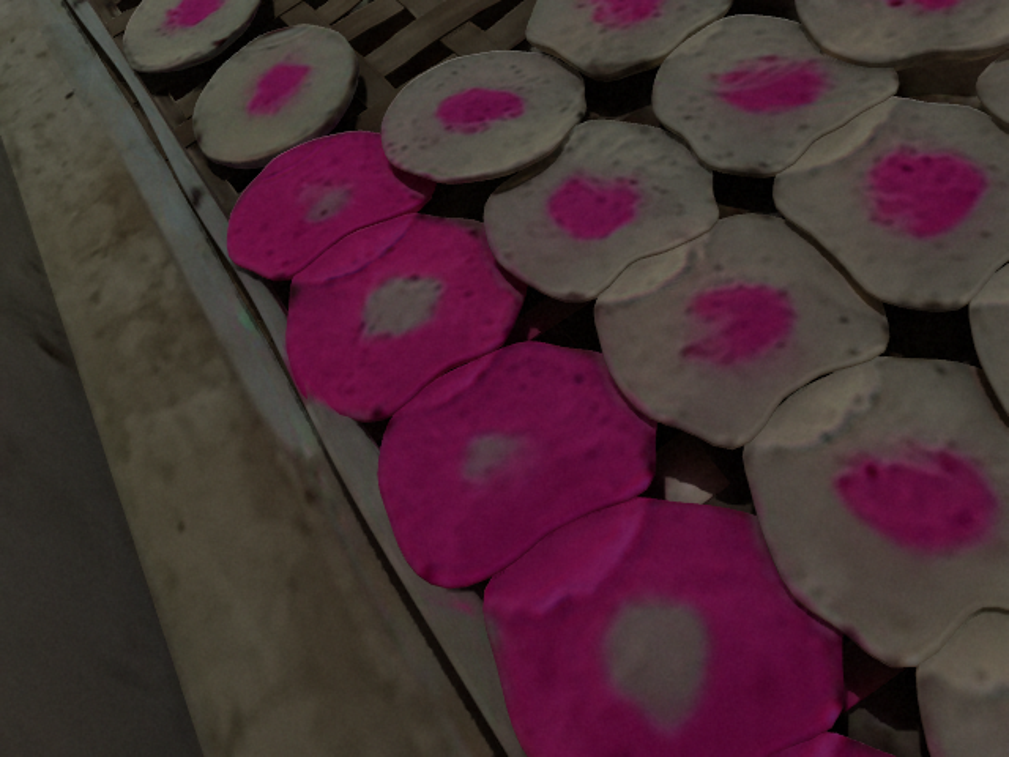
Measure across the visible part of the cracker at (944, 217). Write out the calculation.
True span ~ 6.6 cm
Opposite edges: (845, 126), (999, 268)
Span in the image = sqrt((999 - 845)**2 + (268 - 126)**2) = 209 px
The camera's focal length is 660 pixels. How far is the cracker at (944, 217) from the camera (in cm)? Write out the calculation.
Distance = focal length * true span / span in the image = 660 * 6.6 / 209 = 20.8 cm
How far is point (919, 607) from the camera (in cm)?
15.2
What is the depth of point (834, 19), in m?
0.24
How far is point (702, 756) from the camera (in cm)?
14.9
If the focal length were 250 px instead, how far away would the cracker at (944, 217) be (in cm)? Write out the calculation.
Distance = focal length * true span / span in the image = 250 * 6.6 / 209 = 7.9 cm
